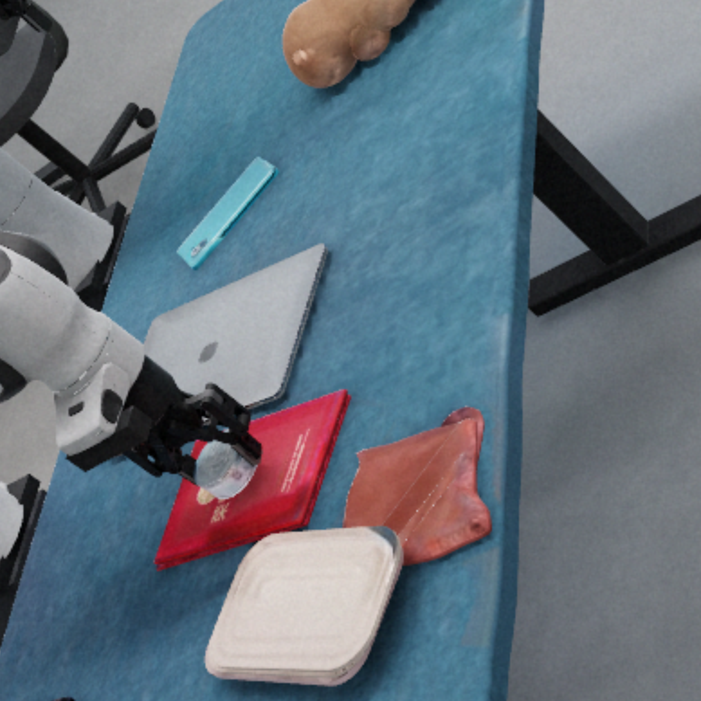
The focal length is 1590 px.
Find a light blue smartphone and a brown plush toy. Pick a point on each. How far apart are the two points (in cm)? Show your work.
Light blue smartphone: pixel (244, 191), depth ≈ 202.6 cm
Brown plush toy: pixel (379, 0), depth ≈ 193.7 cm
Gap across the image ≈ 27.7 cm
Depth gap = 202.6 - 193.7 = 8.9 cm
Distance = sqrt(gap across the image^2 + depth gap^2) = sqrt(27.7^2 + 8.9^2) = 29.1 cm
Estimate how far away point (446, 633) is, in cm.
127.3
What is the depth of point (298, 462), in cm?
155.8
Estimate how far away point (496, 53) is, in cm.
177.3
